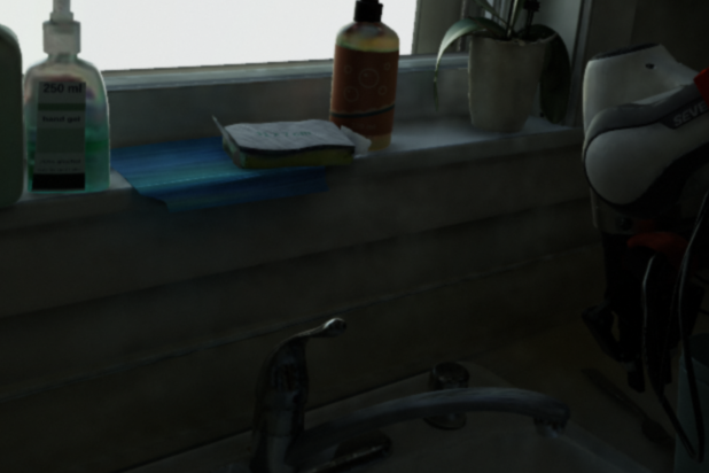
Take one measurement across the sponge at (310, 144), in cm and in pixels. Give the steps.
Real span ≈ 13.6 cm
Endpoints: (222, 141), (368, 147)
Apparent span = sqrt((368 - 222)^2 + (147 - 141)^2) = 146 px
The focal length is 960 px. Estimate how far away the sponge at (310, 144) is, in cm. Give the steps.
Distance = focal length * real span / apparent span = 960 * 13.6 / 146 = 89.4 cm
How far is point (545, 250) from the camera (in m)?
1.23
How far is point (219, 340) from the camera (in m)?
0.93
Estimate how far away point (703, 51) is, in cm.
134.2
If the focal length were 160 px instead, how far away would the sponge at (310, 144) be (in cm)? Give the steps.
Distance = focal length * real span / apparent span = 160 * 13.6 / 146 = 14.9 cm
